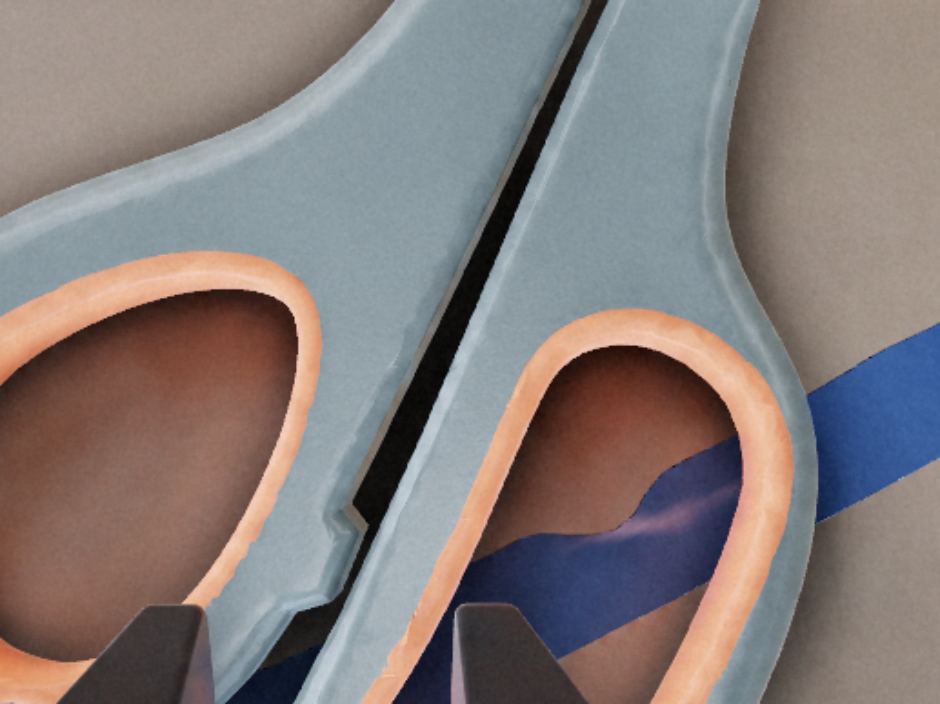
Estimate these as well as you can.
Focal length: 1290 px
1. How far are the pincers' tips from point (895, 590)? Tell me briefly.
Looks like 52 mm.
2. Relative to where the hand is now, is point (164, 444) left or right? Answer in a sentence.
For point (164, 444), it's left.
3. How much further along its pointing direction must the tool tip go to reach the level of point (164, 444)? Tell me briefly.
30 mm more.
